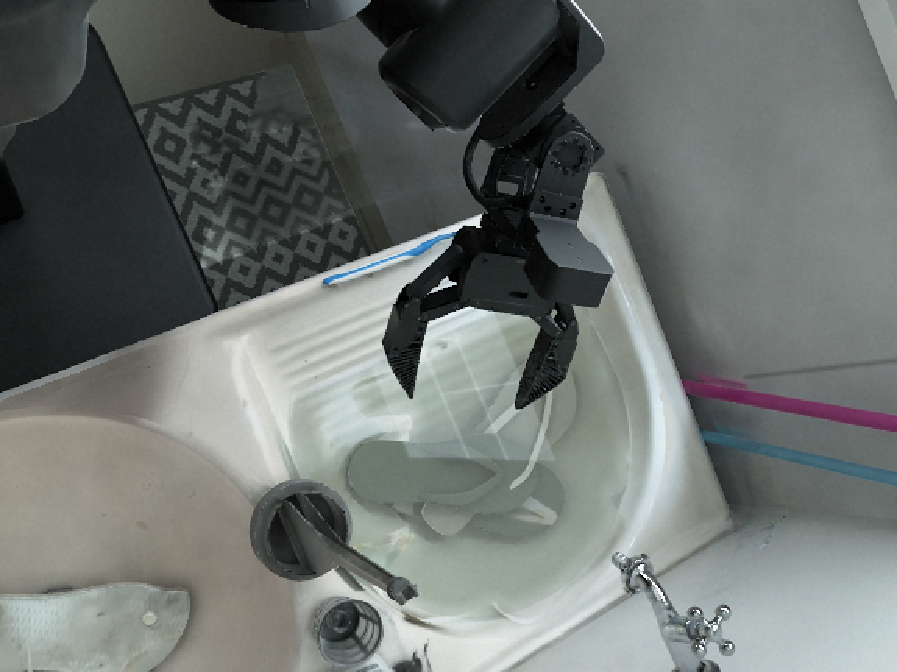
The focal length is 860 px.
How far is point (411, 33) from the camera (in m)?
0.571
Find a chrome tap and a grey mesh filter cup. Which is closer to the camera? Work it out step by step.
Chrome tap: pixel (693, 636), depth ≈ 74.4 cm
Grey mesh filter cup: pixel (336, 626), depth ≈ 90.1 cm
Compare the depths: 74.4 < 90.1
Answer: chrome tap
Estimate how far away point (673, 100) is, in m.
0.982
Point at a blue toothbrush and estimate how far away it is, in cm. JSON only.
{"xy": [425, 248], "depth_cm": 96.0}
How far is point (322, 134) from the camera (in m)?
1.871
